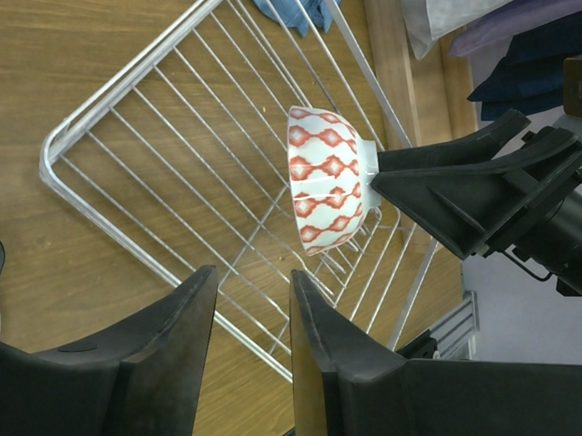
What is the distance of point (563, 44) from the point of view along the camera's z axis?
1.673 ft

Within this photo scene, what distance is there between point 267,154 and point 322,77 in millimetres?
151

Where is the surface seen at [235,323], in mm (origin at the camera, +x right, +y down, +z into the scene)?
(-64, 122, 461)

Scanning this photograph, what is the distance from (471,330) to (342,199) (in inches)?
30.33

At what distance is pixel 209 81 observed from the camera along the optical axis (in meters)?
0.435

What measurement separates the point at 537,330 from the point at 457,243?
688mm

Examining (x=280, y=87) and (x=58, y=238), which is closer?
(x=58, y=238)

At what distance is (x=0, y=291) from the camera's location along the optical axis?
0.308 metres

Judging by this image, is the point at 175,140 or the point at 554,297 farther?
the point at 554,297

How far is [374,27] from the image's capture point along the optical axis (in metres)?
0.620

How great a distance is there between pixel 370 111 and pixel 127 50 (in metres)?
0.382

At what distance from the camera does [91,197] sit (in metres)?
0.353

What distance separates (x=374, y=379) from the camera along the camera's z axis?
0.044m

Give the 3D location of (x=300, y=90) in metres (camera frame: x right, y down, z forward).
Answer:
(0.011, -0.155, 0.492)

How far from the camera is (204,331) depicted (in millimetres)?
127

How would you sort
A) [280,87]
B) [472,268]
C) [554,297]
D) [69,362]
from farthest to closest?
[472,268] > [554,297] > [280,87] > [69,362]

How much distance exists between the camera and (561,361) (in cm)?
80.3
